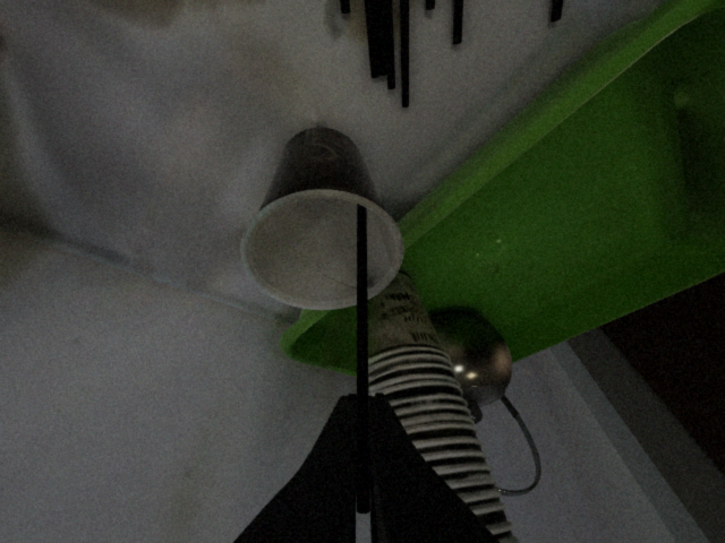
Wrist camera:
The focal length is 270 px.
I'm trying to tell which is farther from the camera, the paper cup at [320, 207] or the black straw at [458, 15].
paper cup
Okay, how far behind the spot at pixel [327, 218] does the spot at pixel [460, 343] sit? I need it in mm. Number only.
77
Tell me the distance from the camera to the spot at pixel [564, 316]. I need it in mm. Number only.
317
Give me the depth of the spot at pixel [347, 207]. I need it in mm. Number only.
190
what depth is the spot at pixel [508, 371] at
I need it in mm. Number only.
271
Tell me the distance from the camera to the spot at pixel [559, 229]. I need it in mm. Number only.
238
